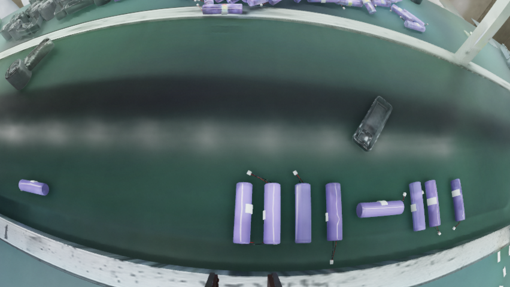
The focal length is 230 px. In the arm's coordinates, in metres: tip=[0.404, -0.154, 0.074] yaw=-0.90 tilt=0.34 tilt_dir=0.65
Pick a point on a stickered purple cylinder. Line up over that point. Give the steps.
Stickered purple cylinder: pixel (336, 215)
Spot straight below the gripper: (242, 267)
Gap right in the image ≈ 0.106 m
Gap up in the image ≈ 0.054 m
Image right, in the arm's axes = (cos(yaw), sin(yaw)) = (cos(-0.90), sin(-0.90)) = (0.622, -0.783)
Image up, in the arm's axes = (-sin(yaw), cos(yaw)) = (0.783, 0.622)
Move = gap right × image right + gap up × image up = 0.106 × (0.622, -0.783) + 0.054 × (0.783, 0.622) = (0.108, -0.049) m
New position = tip + move = (0.404, -0.154) + (0.108, -0.049) = (0.512, -0.203) m
Distance to move = √(0.108² + (-0.049)²) = 0.119 m
Already lined up (within 0.02 m)? 0.119 ≥ 0.02, so no
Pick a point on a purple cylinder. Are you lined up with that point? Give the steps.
Purple cylinder: pixel (246, 207)
Spot straight below the gripper: (242, 267)
Gap right in the image ≈ 0.004 m
Gap up in the image ≈ 0.067 m
Image right, in the arm's axes = (cos(yaw), sin(yaw)) = (cos(-0.90), sin(-0.90)) = (0.622, -0.783)
Image up, in the arm's axes = (-sin(yaw), cos(yaw)) = (0.783, 0.622)
Move = gap right × image right + gap up × image up = 0.004 × (0.622, -0.783) + 0.067 × (0.783, 0.622) = (0.055, 0.039) m
New position = tip + move = (0.404, -0.154) + (0.055, 0.039) = (0.459, -0.115) m
Distance to move = √(0.055² + 0.039²) = 0.067 m
Lined up (within 0.02 m)? 0.067 ≥ 0.02, so no
